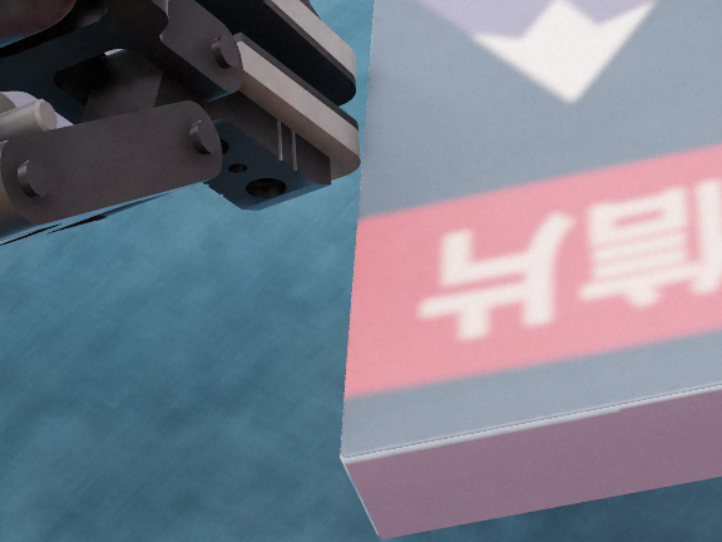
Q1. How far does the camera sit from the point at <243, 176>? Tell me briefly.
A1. Looks like 0.464 meters.

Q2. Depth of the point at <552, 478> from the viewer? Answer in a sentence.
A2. I'd estimate 0.423 meters.

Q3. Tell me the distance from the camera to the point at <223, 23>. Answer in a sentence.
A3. The point at <223, 23> sits about 0.466 meters away.

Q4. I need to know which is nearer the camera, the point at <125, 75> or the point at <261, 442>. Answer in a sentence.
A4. The point at <125, 75> is in front.

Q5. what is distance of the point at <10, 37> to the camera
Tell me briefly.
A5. Maybe 0.405 meters.

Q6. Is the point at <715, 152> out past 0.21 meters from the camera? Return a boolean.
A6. true

